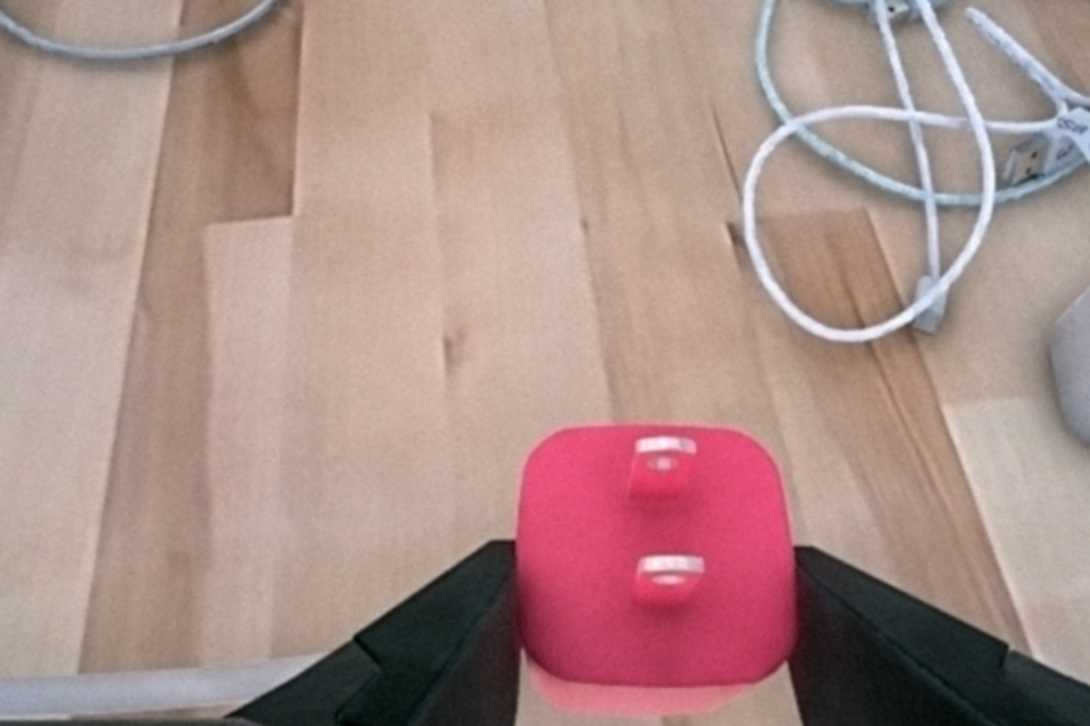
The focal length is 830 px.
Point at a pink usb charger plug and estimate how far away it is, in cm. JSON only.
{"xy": [663, 547], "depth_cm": 9.9}
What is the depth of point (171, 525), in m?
0.218
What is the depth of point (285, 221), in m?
0.266
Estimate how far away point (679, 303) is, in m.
0.251
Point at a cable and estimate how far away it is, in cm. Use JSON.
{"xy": [193, 45], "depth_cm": 29.7}
